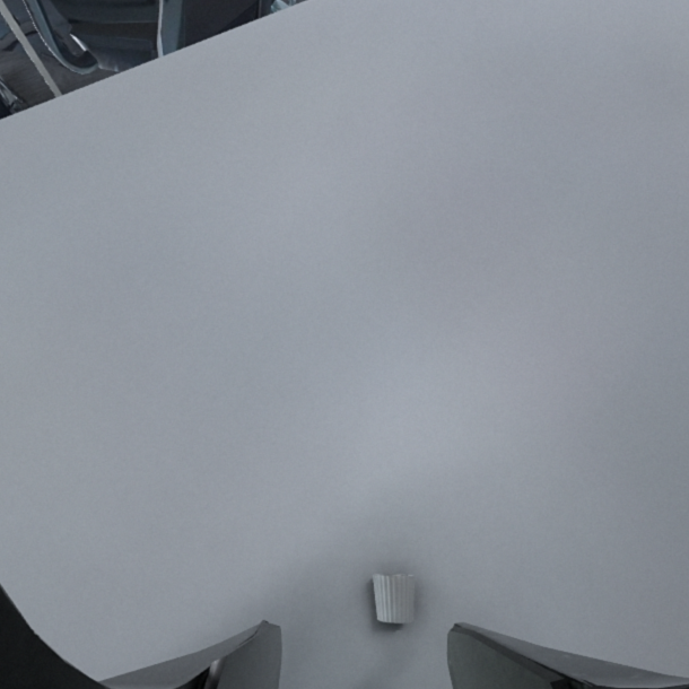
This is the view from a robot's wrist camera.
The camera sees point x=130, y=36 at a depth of 86.6 centimetres.
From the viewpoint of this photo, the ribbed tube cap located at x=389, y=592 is 14.9 centimetres away.
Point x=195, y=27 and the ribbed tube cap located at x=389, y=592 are 114.7 centimetres apart.
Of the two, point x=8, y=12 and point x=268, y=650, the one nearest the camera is point x=268, y=650.
